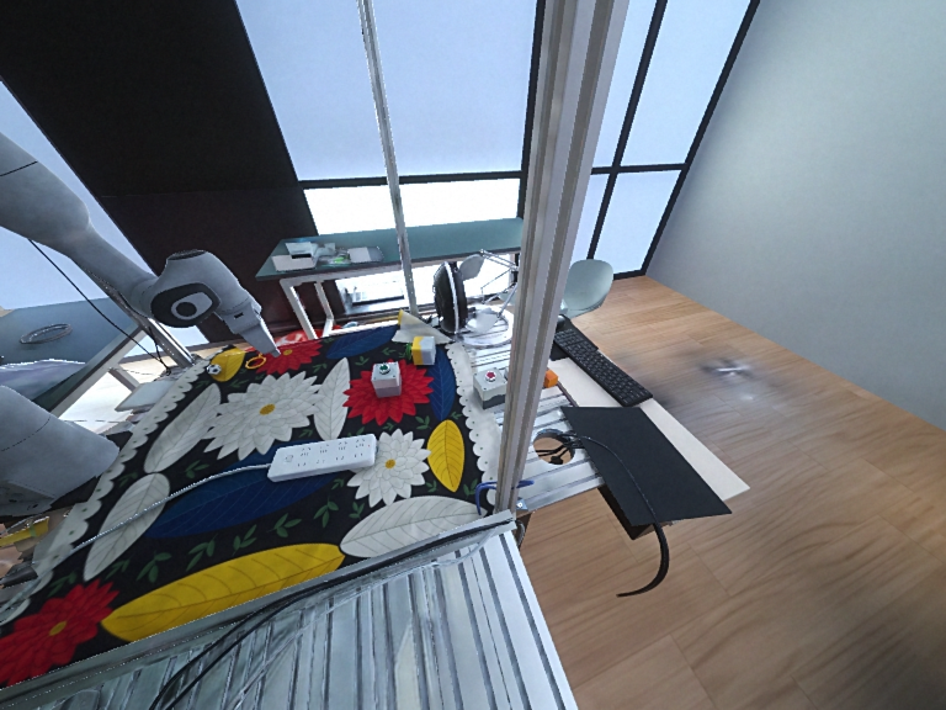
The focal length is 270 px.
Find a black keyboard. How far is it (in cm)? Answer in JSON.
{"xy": [615, 379], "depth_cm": 83.7}
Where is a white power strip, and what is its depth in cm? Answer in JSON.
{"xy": [347, 450], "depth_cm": 65.0}
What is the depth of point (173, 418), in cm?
75.3
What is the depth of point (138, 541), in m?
0.54
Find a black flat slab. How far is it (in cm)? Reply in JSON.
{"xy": [663, 460], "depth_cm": 63.4}
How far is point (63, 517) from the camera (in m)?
0.56
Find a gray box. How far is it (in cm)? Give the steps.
Position in the image: (494, 395)
Endpoints: (484, 369), (496, 405)
Span in pixels = √((496 - 484)² + (405 - 369)²) = 38 px
Physical span ≈ 10.6 cm
Distance = focal length × physical span / span in pixels = 270 × 10.6 / 38 = 75.3 cm
